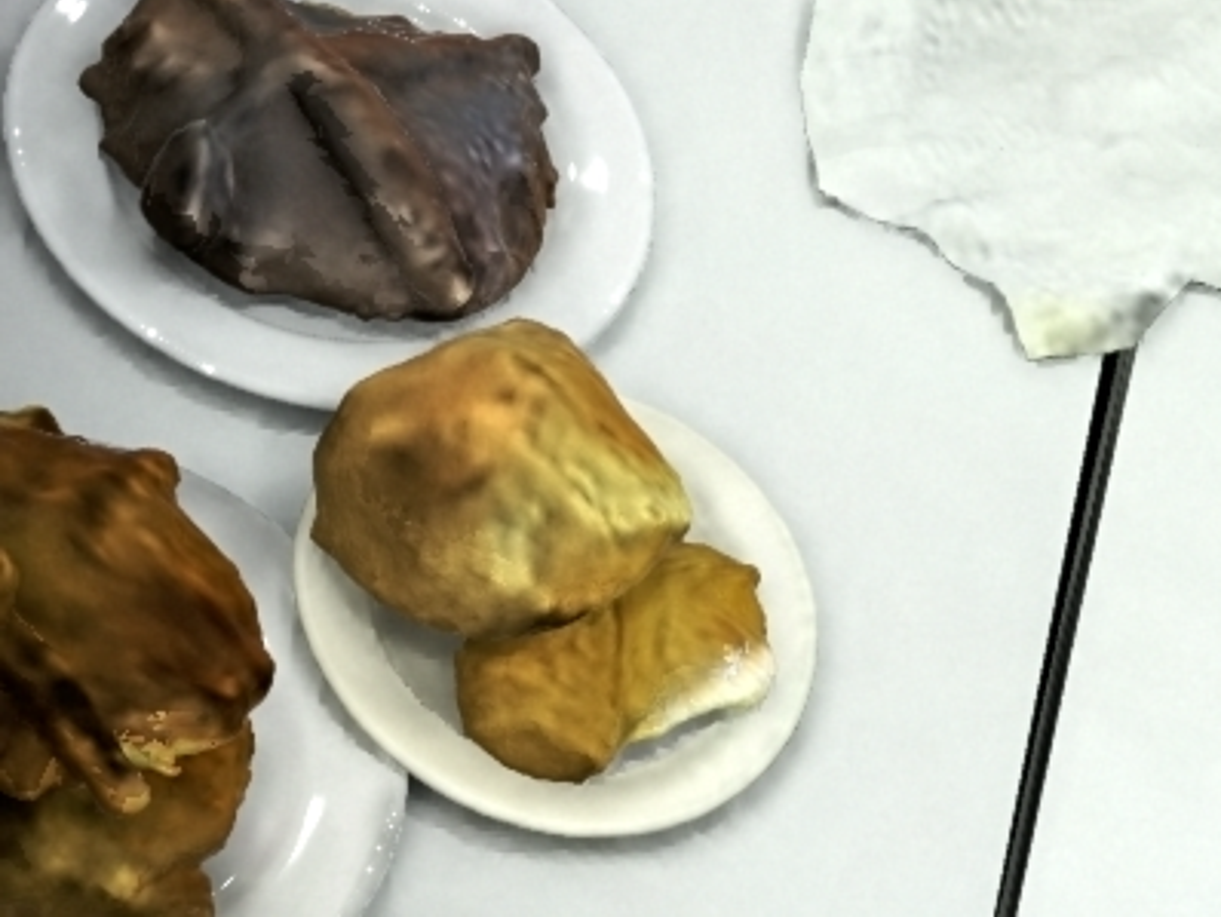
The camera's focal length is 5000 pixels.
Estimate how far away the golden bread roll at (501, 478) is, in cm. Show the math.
Actual size ≈ 8.6 cm
Opposite edges: (359, 587), (615, 392)
Size in the image = √((615 - 359)² + (587 - 392)²) = 322 px
Distance from the camera = focal length · actual size / size in the image = 5000 · 8.6 / 322 = 133.5 cm
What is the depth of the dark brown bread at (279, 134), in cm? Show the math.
Actual size ≈ 13.8 cm
Opposite edges: (80, 79), (545, 209)
Size in the image = √((545 - 80)² + (209 - 79)²) = 483 px
Distance from the camera = focal length · actual size / size in the image = 5000 · 13.8 / 483 = 142.9 cm
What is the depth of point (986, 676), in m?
1.41
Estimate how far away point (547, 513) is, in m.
1.32
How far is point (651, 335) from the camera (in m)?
1.45
